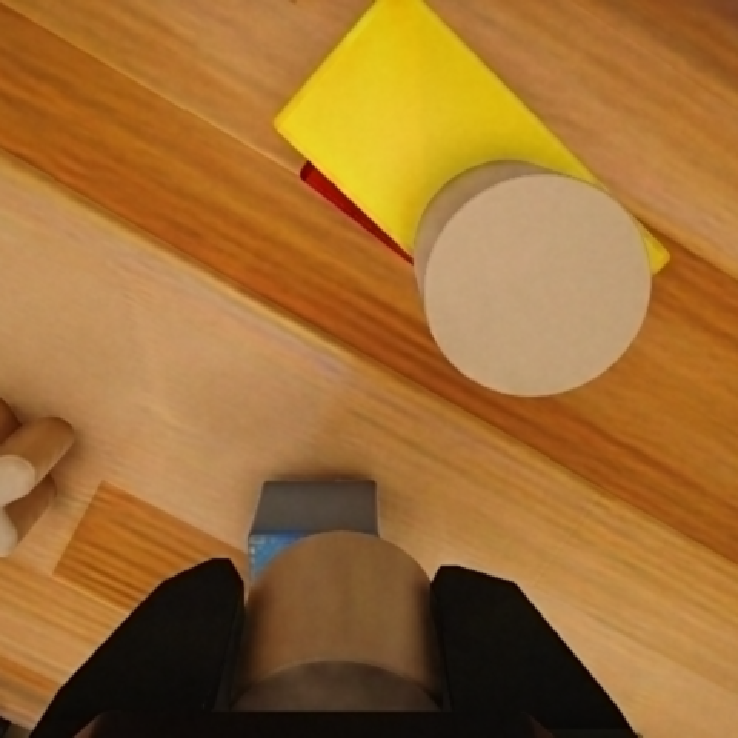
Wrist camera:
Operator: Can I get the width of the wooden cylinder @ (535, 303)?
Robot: About 0.033 meters.
